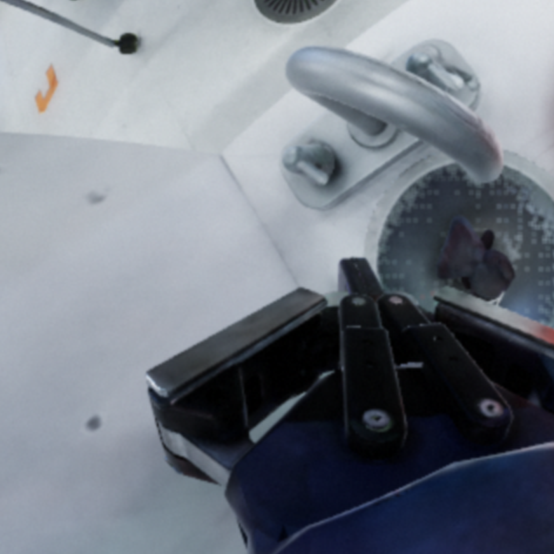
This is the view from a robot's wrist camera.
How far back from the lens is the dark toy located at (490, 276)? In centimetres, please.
about 26.0 cm

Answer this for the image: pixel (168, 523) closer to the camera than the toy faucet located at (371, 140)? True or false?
true

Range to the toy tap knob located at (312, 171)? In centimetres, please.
about 24.4 cm

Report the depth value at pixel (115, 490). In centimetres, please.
about 13.5 cm

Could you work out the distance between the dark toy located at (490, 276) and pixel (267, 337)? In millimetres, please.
about 218 mm

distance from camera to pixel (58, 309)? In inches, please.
about 6.2 in

